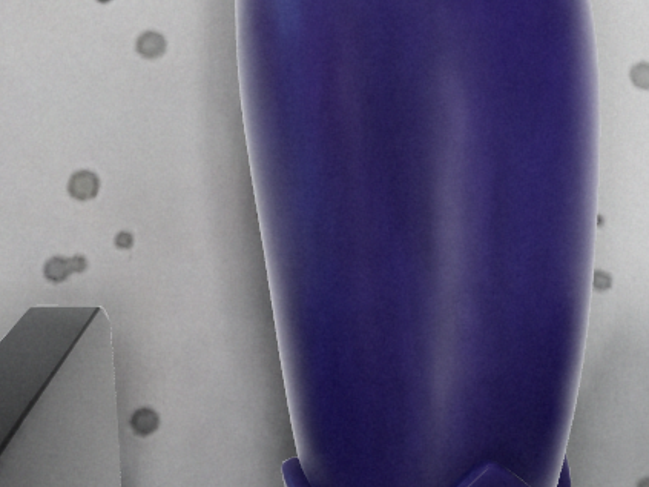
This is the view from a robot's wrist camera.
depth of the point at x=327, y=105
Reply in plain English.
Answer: Around 8.7 centimeters.
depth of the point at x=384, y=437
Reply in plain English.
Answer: Around 8.6 centimeters.
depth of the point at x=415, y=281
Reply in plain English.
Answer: Around 8.4 centimeters.
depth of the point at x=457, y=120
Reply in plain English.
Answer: Around 8.4 centimeters.
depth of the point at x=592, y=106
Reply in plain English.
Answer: Around 9.2 centimeters.
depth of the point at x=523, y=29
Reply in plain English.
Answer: Around 8.7 centimeters.
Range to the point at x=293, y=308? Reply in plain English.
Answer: I'd estimate 9.0 centimeters.
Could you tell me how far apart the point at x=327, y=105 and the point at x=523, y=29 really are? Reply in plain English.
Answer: 1.6 centimeters or so.
